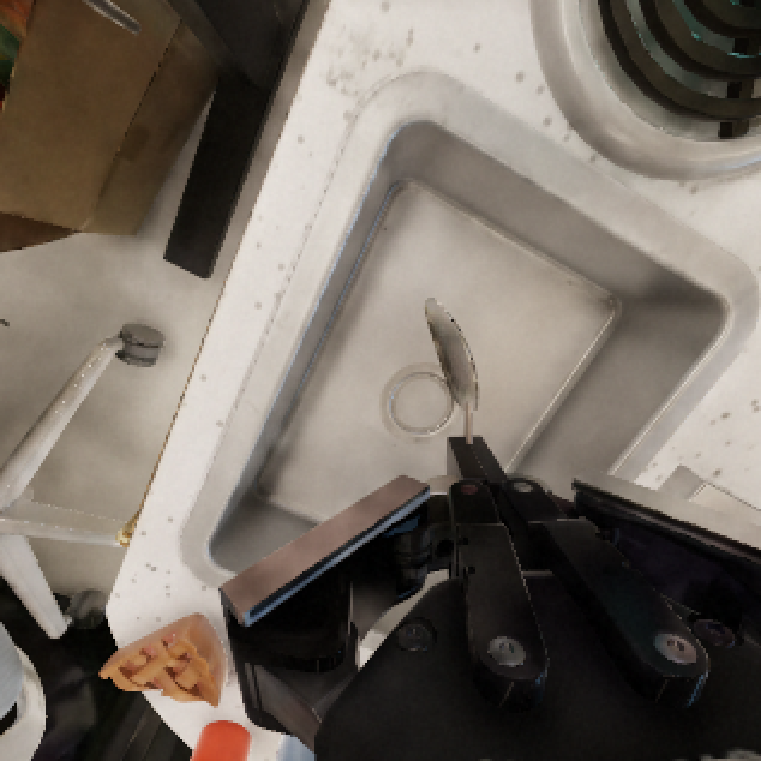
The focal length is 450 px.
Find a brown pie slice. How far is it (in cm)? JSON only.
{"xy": [152, 666], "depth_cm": 24.2}
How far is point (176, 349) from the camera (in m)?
0.760
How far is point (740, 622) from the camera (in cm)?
8.8
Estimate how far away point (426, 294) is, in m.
0.251
